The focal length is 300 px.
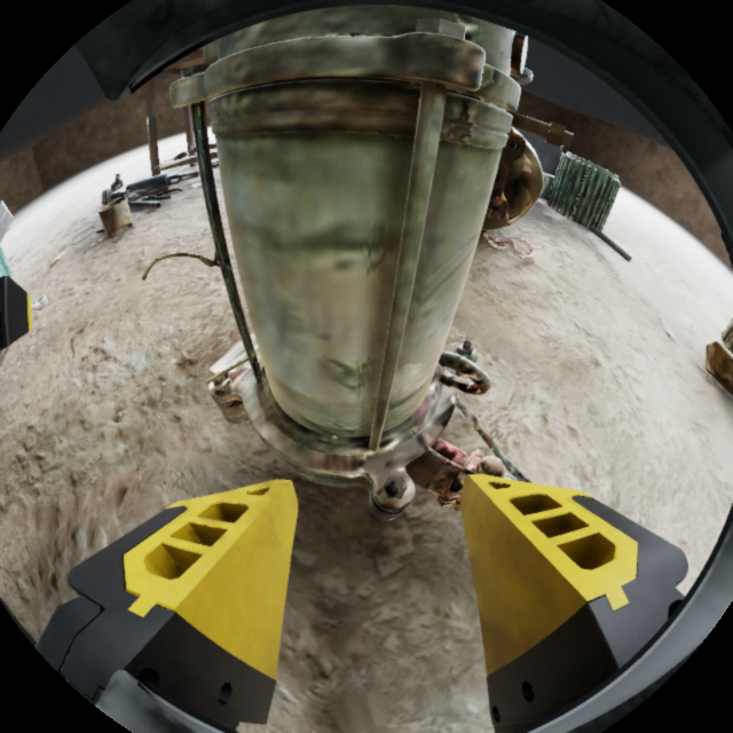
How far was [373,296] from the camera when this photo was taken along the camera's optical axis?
9.2 centimetres

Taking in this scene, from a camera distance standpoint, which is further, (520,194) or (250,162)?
(520,194)

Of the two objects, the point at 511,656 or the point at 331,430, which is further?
the point at 331,430

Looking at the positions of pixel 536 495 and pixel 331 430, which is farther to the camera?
pixel 331 430

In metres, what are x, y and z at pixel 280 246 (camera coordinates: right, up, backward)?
(-0.025, 0.035, -0.081)

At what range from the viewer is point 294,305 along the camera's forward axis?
0.319 ft

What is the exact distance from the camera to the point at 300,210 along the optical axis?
2.77 inches

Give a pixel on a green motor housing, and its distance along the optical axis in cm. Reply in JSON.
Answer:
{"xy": [580, 202], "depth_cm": 69.6}

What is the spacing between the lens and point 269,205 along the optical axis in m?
0.072

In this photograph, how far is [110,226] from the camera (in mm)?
504

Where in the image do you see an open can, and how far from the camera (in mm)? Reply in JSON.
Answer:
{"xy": [109, 213], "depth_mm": 479}

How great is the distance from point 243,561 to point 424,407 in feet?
0.474

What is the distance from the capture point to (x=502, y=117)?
0.058 metres

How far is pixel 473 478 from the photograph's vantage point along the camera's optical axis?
81 mm

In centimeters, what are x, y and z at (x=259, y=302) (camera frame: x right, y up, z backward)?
(-4.1, 2.4, -10.7)

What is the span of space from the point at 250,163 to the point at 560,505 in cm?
11.7

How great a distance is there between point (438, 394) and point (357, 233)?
0.136 meters

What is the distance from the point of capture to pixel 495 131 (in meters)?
0.062

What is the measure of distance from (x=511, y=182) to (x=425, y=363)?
475 millimetres
